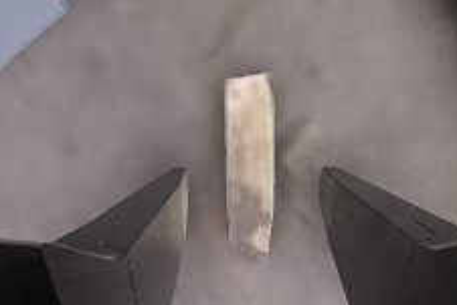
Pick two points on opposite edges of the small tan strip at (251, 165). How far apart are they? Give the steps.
Actual size: about 1.3 cm
Edge pixels: (226, 165), (272, 165)
Size in pixels = 272 - 226 = 46 px
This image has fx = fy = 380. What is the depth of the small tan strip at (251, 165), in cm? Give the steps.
Depth = focal length * actual size / size in pixels = 380 * 1.3 / 46 = 10.7 cm
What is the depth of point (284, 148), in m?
0.111
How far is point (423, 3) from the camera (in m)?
0.098
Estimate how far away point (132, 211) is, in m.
0.075
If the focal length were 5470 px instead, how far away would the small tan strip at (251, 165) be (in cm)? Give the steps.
Depth = focal length * actual size / size in pixels = 5470 * 1.3 / 46 = 154.6 cm
